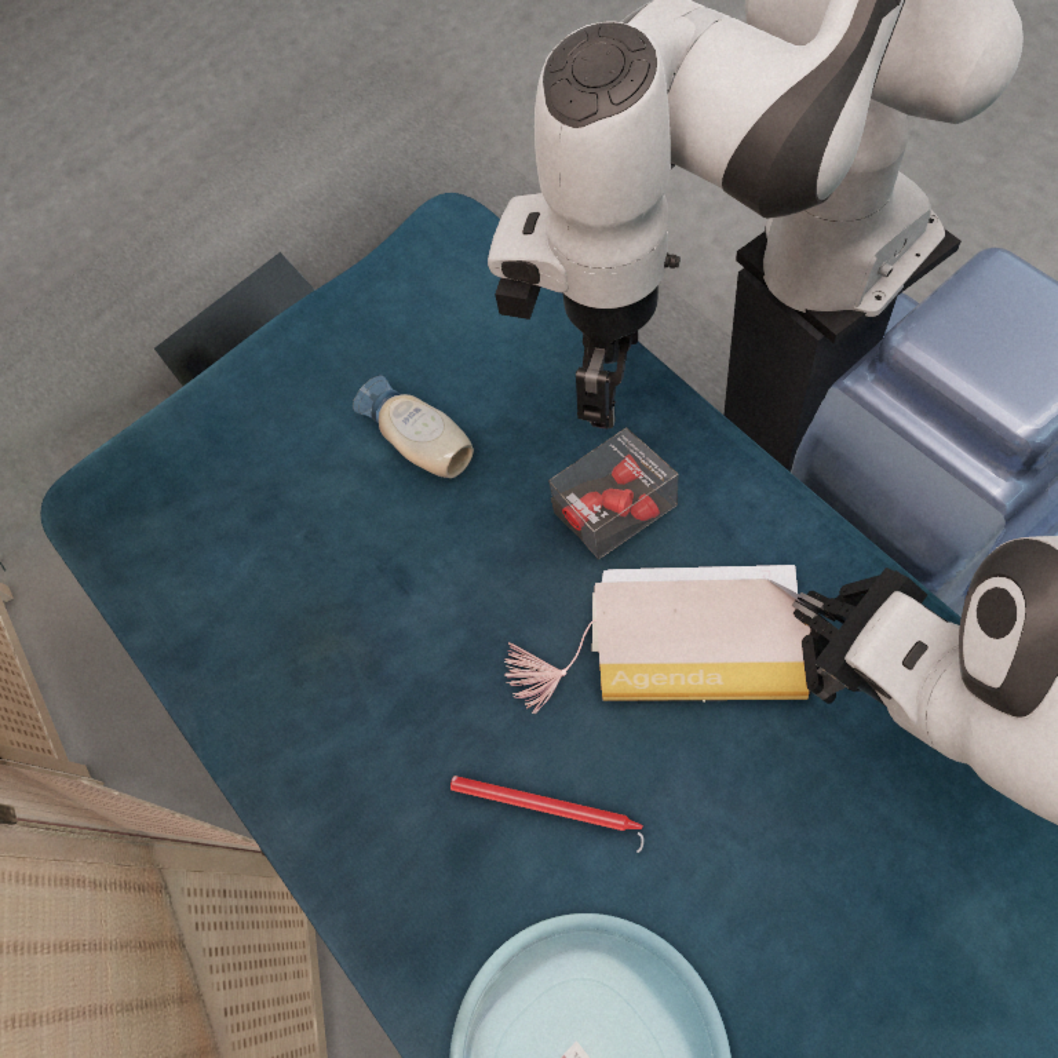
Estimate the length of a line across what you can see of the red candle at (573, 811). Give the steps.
Physical size ≈ 19.4 cm
Edges: (450, 782), (641, 827)
Size in the image = √((641 - 450)² + (827 - 782)²) = 196 px
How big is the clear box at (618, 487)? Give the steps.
Physical size ≈ 11.1 cm
Edges: (575, 518), (661, 458)
Size in the image = √((661 - 575)² + (518 - 458)²) = 105 px
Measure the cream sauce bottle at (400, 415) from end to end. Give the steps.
Physical size ≈ 15.8 cm
Edges: (362, 385), (465, 468)
Size in the image = √((465 - 362)² + (468 - 385)²) = 132 px
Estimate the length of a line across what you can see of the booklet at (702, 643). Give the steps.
Physical size ≈ 14.8 cm
Edges: (701, 567), (704, 702)
Size in the image = √((704 - 701)² + (702 - 567)²) = 135 px
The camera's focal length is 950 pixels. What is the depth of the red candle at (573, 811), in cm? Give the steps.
Depth = focal length × physical size / size in the image = 950 × 19.4 / 196 = 94.0 cm
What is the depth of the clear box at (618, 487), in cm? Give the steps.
Depth = focal length × physical size / size in the image = 950 × 11.1 / 105 = 100.4 cm
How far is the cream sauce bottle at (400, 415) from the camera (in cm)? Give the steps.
Depth = focal length × physical size / size in the image = 950 × 15.8 / 132 = 113.7 cm
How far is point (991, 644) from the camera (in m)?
0.599
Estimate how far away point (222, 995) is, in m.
1.261
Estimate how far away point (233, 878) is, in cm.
137.5
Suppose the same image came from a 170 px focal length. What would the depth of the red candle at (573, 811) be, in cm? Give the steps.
Depth = focal length × physical size / size in the image = 170 × 19.4 / 196 = 16.8 cm
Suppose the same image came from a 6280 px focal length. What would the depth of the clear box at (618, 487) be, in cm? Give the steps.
Depth = focal length × physical size / size in the image = 6280 × 11.1 / 105 = 663.9 cm
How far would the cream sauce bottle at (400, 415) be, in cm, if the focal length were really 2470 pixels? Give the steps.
Depth = focal length × physical size / size in the image = 2470 × 15.8 / 132 = 295.7 cm
